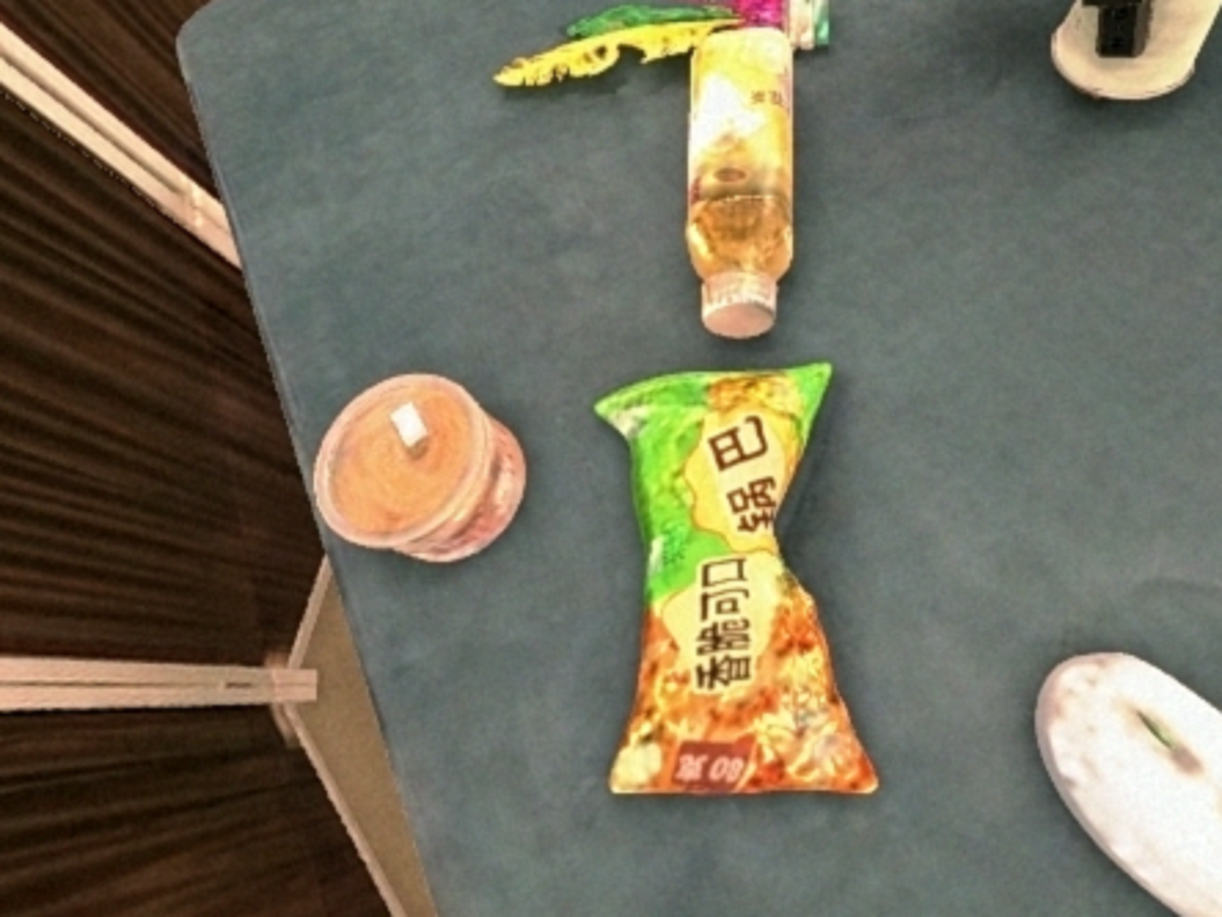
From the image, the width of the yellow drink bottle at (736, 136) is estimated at 5.4 cm.
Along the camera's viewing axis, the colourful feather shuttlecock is 48.6 cm out.
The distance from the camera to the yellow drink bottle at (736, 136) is 35.6 cm.
